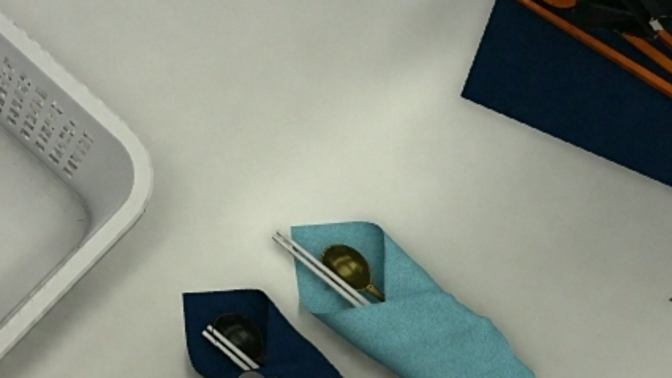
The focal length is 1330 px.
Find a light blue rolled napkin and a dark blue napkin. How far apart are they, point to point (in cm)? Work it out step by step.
Light blue rolled napkin: at (471, 362), depth ≈ 91.1 cm
Dark blue napkin: at (598, 109), depth ≈ 99.9 cm
Offset across the image ≈ 21.0 cm
Depth offset = 99.9 − 91.1 = 8.8 cm
Distance = √(offset across the image² + depth offset²) = √(21.0² + 8.8²) = 22.8 cm
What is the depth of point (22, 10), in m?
0.945
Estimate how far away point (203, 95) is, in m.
0.952
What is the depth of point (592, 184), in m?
0.987
